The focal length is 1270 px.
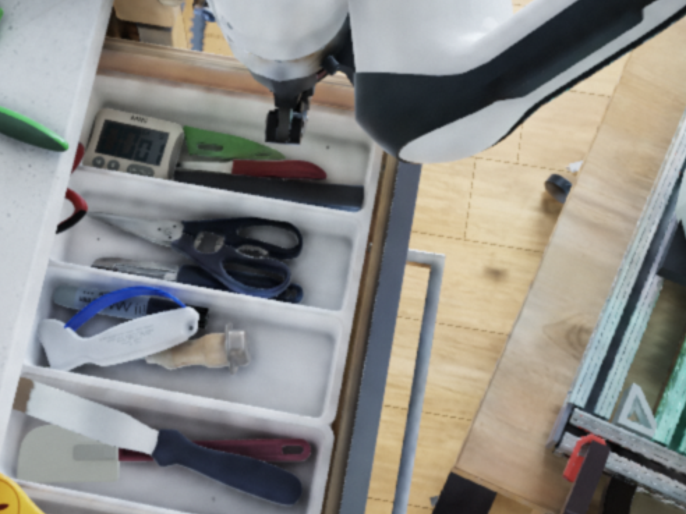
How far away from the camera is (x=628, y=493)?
1.094 metres

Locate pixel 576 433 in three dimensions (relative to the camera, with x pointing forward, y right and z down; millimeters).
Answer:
(1117, 203, 154)

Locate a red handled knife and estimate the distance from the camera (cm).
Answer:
(248,170), 116.7 cm

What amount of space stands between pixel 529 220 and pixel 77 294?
1000mm

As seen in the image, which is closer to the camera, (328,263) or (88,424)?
(88,424)

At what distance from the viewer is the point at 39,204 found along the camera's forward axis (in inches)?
39.27

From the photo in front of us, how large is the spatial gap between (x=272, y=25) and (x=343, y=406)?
0.378 m

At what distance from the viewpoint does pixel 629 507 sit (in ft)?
3.579

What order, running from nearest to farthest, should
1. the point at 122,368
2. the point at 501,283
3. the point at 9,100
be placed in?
1. the point at 9,100
2. the point at 122,368
3. the point at 501,283

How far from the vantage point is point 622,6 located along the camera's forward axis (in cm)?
62.0

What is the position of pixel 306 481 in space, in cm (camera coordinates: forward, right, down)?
(109.0, -3.2, 19.3)

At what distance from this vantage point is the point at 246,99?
114.9 centimetres

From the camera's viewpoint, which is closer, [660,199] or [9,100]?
[9,100]

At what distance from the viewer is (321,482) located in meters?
1.045

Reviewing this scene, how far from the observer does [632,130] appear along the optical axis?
1233 mm

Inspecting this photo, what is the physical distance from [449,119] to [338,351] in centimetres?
41.0

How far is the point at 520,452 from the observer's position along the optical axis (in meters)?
1.146

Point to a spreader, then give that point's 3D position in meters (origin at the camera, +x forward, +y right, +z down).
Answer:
(120,433), at (1.064, -0.188, 0.150)

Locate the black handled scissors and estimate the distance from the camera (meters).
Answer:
(193, 229), 1.143 meters

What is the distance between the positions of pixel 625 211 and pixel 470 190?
2.540 feet

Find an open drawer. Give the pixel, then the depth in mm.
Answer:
(347, 456), 1010 mm
